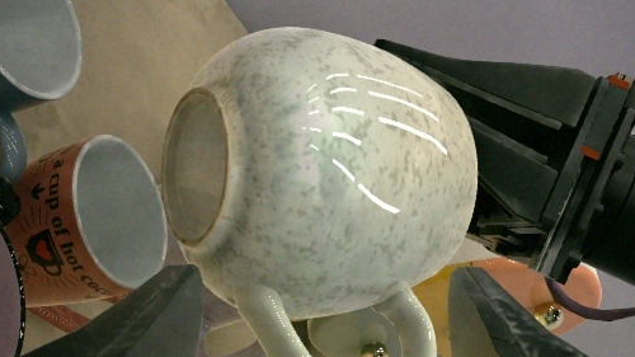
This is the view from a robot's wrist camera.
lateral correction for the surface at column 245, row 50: left 3 cm
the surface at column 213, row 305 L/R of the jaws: left
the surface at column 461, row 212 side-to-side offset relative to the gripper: right 4 cm
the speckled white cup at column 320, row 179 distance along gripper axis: 7 cm
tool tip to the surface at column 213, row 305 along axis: 19 cm
